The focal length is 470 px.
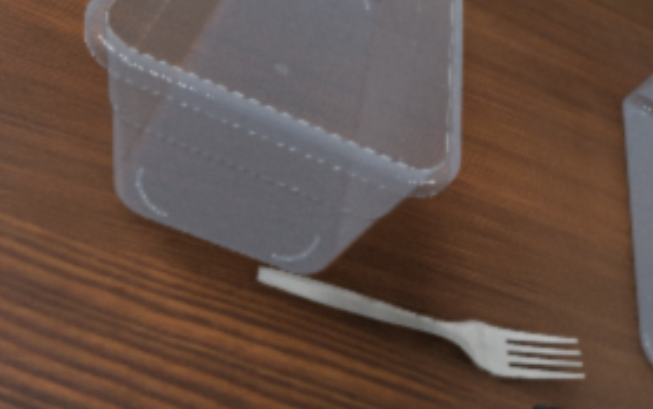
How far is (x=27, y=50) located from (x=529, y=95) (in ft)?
1.243

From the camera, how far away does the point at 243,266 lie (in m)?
0.221

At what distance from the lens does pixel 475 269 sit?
28.4 cm

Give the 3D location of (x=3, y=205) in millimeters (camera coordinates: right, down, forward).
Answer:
(-145, 1, 188)

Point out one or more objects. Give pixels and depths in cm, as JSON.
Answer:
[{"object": "white fork", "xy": [480, 344], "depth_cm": 24.6}]

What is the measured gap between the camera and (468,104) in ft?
1.248

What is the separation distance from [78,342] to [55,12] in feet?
0.658

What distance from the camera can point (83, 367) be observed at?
0.547 ft

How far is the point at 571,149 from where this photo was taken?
0.403m

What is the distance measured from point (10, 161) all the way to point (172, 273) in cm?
9.3

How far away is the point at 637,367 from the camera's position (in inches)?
11.53

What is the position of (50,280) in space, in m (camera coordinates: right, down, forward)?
(-0.118, 0.033, 0.179)

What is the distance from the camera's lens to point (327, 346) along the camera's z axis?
21.6cm

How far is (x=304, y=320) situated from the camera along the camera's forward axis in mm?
219
